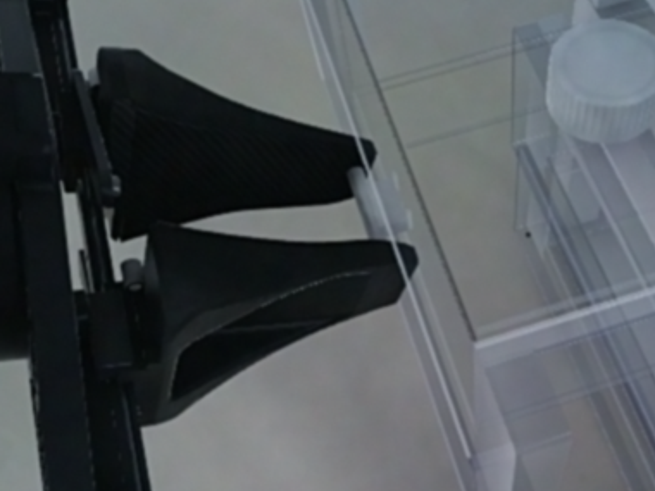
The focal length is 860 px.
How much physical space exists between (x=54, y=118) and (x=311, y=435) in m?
0.219

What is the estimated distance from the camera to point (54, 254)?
17.3cm

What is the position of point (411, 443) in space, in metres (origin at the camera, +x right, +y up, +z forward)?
(0.038, -0.089, 0.381)

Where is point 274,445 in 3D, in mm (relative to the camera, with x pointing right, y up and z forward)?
(-23, -91, 391)

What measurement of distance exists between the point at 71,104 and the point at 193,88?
3.0cm

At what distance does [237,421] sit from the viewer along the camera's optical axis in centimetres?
40.0

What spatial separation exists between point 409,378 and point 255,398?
0.072 meters

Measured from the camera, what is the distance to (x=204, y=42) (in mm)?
530

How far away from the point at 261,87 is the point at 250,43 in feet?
0.115

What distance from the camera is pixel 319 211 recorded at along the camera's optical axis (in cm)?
45.4

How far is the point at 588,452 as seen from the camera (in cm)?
36.5

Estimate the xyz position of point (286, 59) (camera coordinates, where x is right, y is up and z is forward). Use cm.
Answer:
(-2.3, 10.9, 51.3)

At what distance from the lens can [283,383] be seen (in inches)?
16.00

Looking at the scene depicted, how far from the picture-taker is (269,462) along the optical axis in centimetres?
38.7

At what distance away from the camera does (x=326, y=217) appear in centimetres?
45.1

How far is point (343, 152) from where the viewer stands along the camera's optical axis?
232 mm
